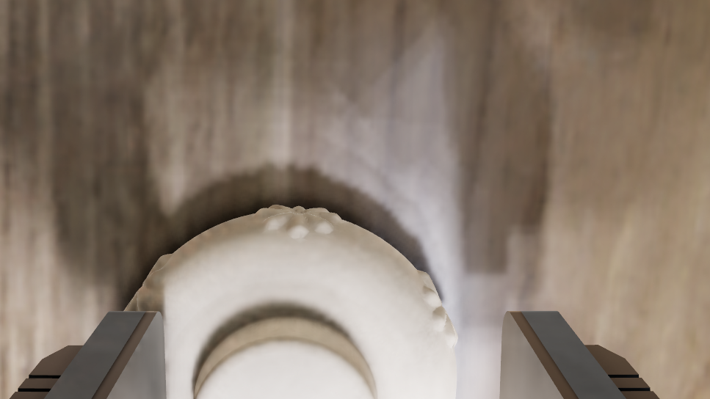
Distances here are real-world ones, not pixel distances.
What's the distance between the spot at (554, 197) and the spot at (596, 29)? Answer: I get 0.027 m.
So how far away from us is the spot at (92, 369) in this picture? Answer: 0.109 m, roughly.
What depth does the camera see the spot at (554, 197) at? Answer: That's 0.154 m.
In this picture, how far from the camera is the spot at (526, 56)? Answer: I'd say 0.149 m.
Depth reading at the spot at (634, 59)? Answer: 0.150 m from the camera.
Estimate the camera's range to the spot at (277, 101). Answer: Approximately 0.148 m.
